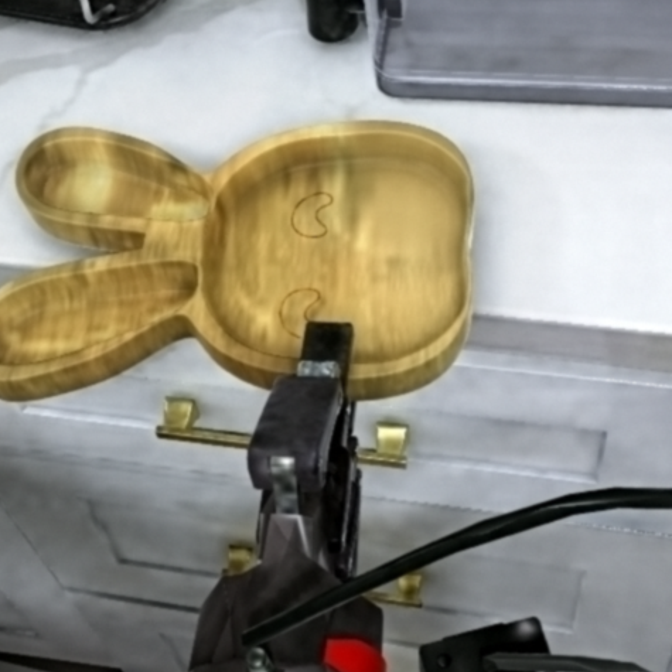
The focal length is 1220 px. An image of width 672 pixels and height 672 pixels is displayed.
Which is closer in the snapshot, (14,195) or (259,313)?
(259,313)

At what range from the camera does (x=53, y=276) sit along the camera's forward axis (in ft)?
1.923

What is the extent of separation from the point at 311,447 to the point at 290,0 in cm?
35.8

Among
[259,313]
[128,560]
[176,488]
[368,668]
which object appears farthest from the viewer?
[128,560]

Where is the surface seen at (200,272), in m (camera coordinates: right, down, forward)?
(-0.064, -0.030, 0.575)

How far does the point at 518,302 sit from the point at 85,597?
0.652m

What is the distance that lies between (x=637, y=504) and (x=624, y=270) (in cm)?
26.0

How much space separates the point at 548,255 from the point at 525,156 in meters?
0.065

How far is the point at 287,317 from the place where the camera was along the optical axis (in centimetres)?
57.6

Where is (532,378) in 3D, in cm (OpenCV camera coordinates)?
(10.3, 2.2, 64.6)

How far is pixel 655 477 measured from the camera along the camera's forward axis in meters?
0.712

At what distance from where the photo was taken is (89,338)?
0.584m

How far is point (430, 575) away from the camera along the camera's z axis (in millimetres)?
916

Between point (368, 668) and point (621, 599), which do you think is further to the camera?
point (621, 599)

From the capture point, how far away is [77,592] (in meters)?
1.098

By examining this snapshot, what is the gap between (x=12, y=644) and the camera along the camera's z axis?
1.320m

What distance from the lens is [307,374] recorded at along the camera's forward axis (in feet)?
1.687

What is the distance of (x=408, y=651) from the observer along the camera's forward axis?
3.448 ft

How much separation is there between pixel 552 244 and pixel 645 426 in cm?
12.8

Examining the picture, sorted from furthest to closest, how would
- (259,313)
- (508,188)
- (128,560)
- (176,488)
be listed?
1. (128,560)
2. (176,488)
3. (508,188)
4. (259,313)

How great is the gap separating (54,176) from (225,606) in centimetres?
28.6

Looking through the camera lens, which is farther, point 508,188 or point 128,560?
point 128,560

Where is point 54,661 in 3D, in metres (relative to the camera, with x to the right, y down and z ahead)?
(-0.340, 0.393, 1.471)
